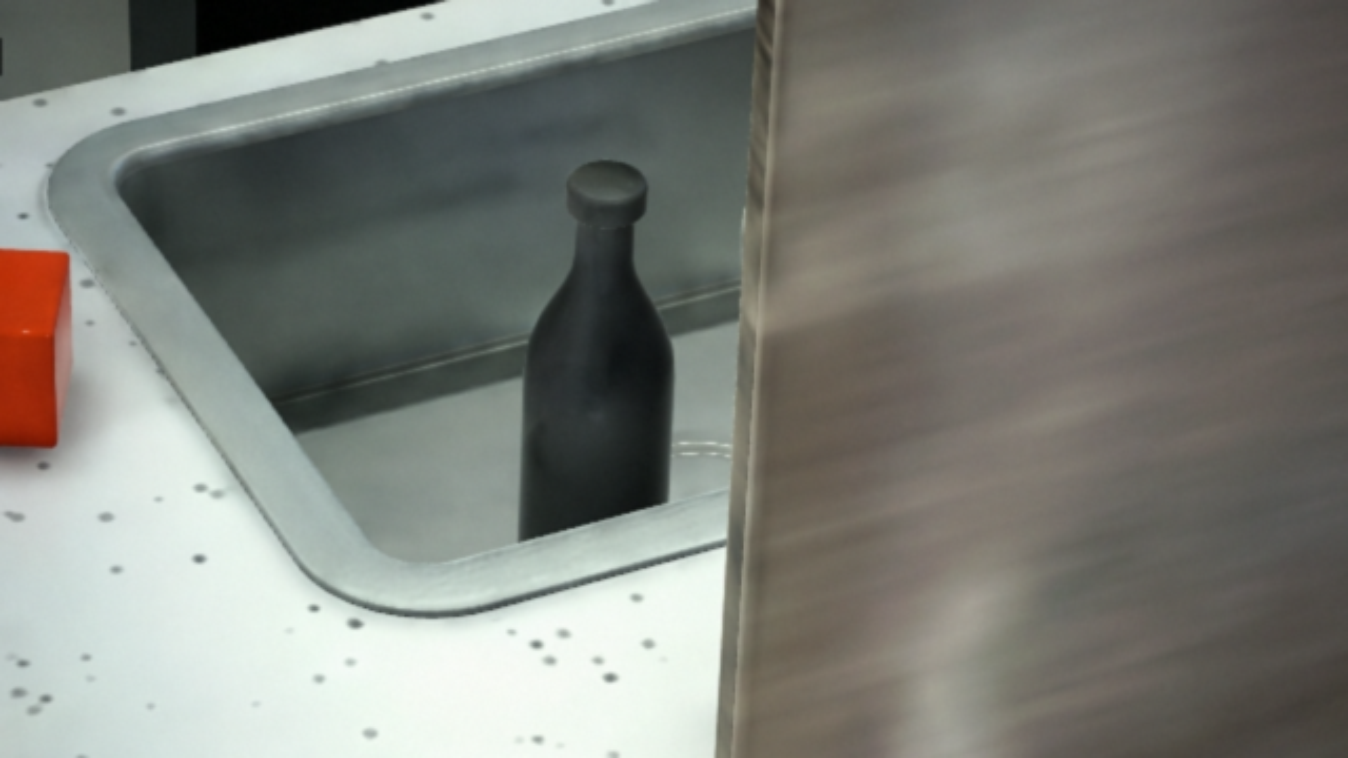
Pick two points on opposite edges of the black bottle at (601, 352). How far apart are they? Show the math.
Actual size ≈ 3.1 cm
Edge pixels: (526, 350), (673, 355)
Apparent size = √((673 − 526)² + (355 − 350)²) = 147 px
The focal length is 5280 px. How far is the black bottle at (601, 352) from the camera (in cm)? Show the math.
Distance from the camera = focal length × actual size / apparent size = 5280 × 3.1 / 147 = 111.3 cm
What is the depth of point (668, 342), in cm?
110.2
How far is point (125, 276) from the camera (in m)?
1.11
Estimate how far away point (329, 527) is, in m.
1.04
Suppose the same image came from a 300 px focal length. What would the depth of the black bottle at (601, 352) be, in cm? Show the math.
Distance from the camera = focal length × actual size / apparent size = 300 × 3.1 / 147 = 6.3 cm
